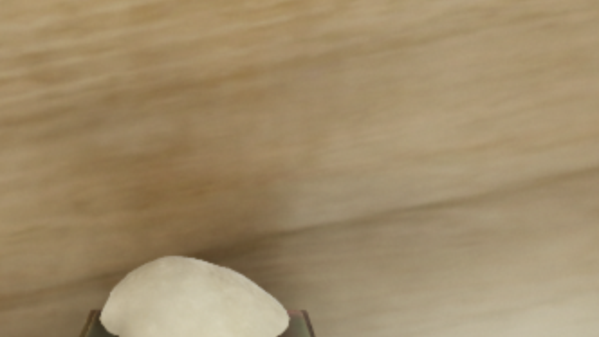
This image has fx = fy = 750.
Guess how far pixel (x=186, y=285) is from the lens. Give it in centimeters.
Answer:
12.9
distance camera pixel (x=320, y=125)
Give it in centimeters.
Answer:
15.7
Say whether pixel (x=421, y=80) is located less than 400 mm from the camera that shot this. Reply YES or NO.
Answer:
YES
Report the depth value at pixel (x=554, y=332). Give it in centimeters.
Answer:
18.0
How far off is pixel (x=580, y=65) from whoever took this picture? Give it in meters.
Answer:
0.159
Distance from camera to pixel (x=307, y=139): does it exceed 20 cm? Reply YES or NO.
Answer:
NO
